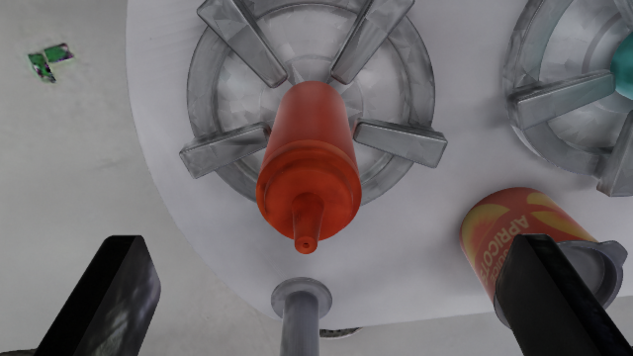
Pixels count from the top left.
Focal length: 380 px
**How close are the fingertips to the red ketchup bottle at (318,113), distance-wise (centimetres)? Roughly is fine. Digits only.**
6

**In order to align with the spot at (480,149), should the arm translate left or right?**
right

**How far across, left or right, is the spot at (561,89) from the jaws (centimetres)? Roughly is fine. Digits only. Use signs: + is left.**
-12

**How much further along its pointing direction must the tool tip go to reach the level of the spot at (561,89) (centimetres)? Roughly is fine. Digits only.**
10

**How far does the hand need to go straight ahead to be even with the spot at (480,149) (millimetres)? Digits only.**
115

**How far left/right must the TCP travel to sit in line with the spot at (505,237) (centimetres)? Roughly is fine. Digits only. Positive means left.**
-10

